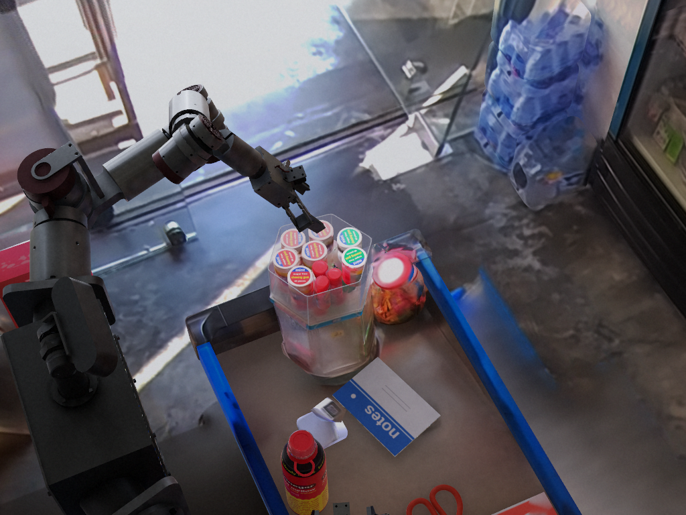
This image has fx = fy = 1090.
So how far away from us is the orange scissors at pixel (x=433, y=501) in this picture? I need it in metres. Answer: 2.19 m
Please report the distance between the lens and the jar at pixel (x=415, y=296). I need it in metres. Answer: 2.37 m
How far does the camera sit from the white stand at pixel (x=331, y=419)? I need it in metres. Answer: 2.14 m
